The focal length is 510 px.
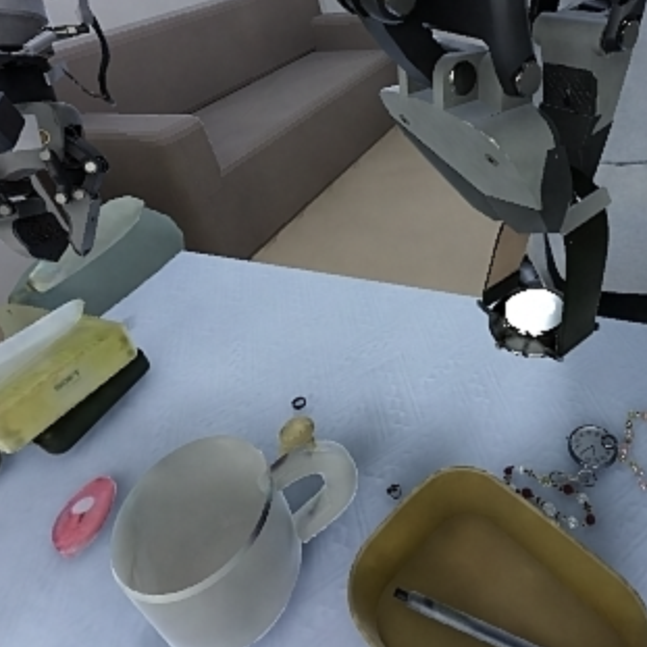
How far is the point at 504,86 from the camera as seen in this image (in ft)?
0.331

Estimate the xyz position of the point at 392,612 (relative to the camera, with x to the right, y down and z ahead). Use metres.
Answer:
(0.055, 0.188, 0.372)

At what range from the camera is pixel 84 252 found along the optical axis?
47.6cm

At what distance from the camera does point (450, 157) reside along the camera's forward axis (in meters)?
0.136

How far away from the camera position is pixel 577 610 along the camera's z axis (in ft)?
1.086

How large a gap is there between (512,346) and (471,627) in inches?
9.45

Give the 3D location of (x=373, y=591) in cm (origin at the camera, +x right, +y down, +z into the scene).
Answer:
(4.2, 17.3, 37.3)

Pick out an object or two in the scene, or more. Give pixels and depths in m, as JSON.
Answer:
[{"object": "yellow tissue box", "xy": [21, 394], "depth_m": 0.528}, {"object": "white mug", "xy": [206, 502], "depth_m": 0.451}, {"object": "pink oval disc", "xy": [75, 529], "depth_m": 0.494}]

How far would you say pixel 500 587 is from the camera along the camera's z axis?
14.06 inches

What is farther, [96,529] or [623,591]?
[96,529]

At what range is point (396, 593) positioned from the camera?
0.371 metres

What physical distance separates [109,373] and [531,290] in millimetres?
480

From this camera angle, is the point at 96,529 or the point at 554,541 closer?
the point at 554,541

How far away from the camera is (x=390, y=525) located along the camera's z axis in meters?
0.366

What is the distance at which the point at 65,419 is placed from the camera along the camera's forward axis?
567 mm

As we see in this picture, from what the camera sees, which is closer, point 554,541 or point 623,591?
point 623,591

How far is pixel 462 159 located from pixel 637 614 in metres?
0.296

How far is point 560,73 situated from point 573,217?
4.4cm
